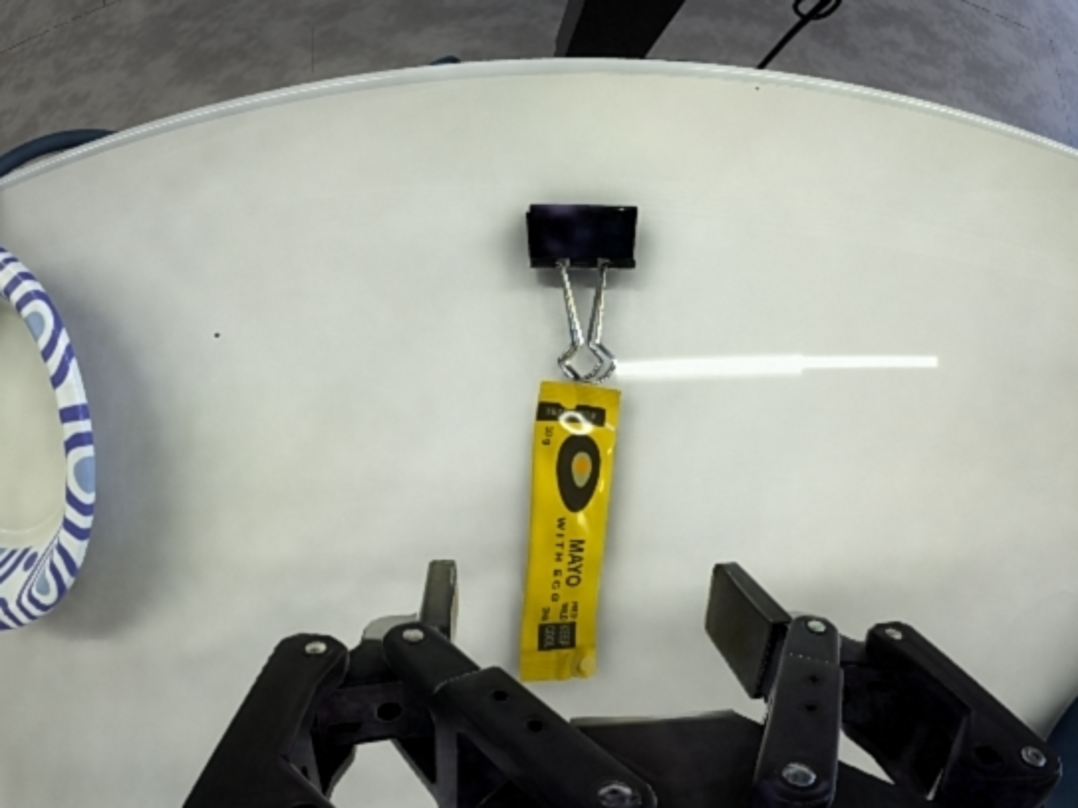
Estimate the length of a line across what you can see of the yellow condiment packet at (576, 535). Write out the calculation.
Physical span ≈ 2.5 cm
Endpoints: (530, 531), (605, 538)
Span in the image = √((605 − 530)² + (538 − 531)²) = 75 px
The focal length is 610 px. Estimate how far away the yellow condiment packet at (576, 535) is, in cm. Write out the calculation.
Distance = focal length × physical span / span in the image = 610 × 2.5 / 75 = 20.3 cm
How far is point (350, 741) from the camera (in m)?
0.110
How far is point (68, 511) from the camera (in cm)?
16.4
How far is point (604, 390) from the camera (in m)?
0.194
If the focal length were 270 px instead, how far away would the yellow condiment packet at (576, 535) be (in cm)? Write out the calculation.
Distance = focal length × physical span / span in the image = 270 × 2.5 / 75 = 9.0 cm
